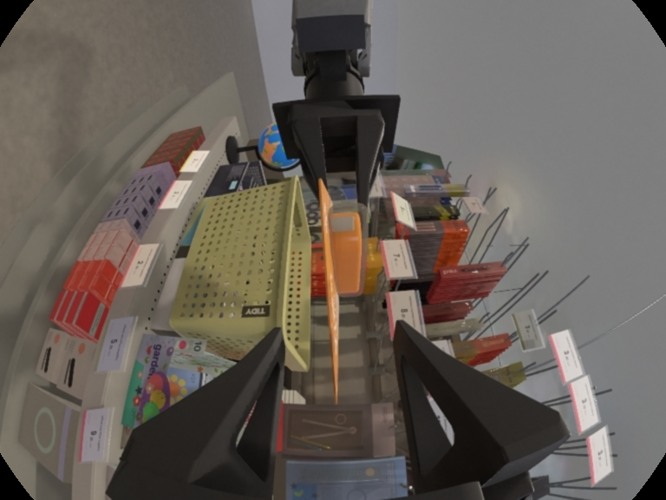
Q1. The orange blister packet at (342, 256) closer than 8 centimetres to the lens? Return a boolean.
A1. false

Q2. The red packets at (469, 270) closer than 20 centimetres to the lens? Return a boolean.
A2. false

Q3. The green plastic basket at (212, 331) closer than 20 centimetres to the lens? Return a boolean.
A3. false

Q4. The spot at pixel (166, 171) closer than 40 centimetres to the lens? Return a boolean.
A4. false

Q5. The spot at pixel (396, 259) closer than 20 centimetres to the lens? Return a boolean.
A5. false

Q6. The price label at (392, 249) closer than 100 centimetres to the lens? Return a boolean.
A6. true

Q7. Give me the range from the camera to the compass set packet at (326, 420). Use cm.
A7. 46.4 centimetres

